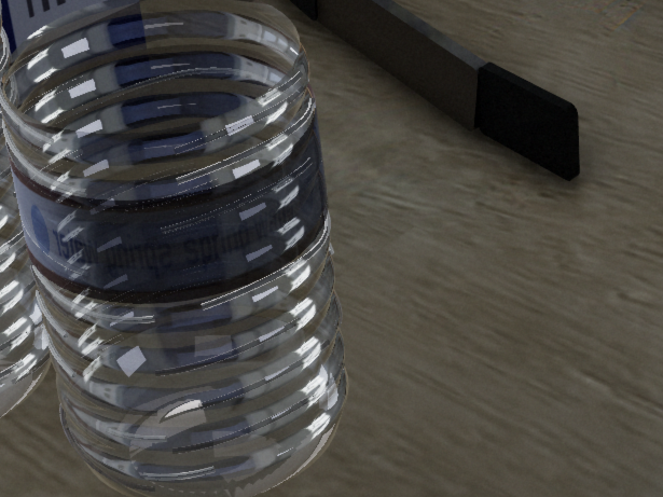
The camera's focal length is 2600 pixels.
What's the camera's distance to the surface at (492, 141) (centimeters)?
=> 61.7
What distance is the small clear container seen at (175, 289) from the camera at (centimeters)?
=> 47.0
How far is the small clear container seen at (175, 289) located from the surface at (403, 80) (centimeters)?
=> 18.6
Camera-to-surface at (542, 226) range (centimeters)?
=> 58.3
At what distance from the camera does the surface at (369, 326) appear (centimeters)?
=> 55.7
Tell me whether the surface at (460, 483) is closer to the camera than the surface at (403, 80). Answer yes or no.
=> yes
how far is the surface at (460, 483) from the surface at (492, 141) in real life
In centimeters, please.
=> 13.2
